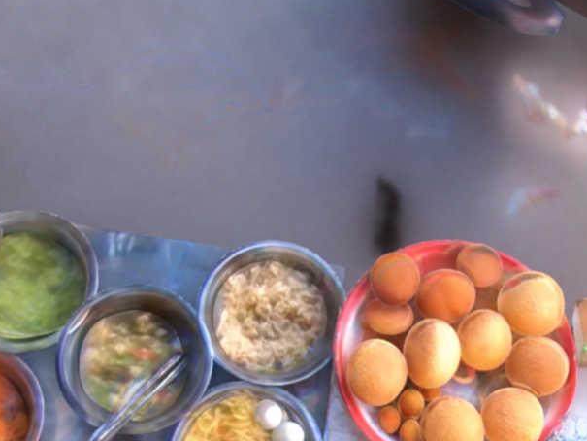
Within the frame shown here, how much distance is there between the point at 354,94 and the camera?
2684 millimetres

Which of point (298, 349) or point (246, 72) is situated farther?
point (246, 72)

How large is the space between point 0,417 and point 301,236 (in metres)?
1.082

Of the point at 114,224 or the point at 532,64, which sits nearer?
the point at 114,224

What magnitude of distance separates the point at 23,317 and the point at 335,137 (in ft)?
3.901

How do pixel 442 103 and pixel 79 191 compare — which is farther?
pixel 442 103

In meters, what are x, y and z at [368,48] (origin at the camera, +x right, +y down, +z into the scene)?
(0.200, -0.461, 2.747)

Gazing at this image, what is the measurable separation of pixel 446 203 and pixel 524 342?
3.491 feet

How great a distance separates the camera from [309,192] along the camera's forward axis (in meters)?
2.558

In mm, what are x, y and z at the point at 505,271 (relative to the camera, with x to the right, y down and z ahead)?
(335, 80, 1619)

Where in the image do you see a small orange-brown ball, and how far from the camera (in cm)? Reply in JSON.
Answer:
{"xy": [407, 402], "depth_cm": 150.9}

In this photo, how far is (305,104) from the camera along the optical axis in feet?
8.732

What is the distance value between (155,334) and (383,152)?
1.146 meters

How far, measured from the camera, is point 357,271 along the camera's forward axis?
248.0 centimetres

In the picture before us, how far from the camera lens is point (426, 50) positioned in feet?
9.042

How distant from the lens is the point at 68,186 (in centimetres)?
252.6

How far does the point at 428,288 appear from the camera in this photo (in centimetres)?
154.2

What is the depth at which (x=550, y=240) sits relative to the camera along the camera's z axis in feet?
8.359
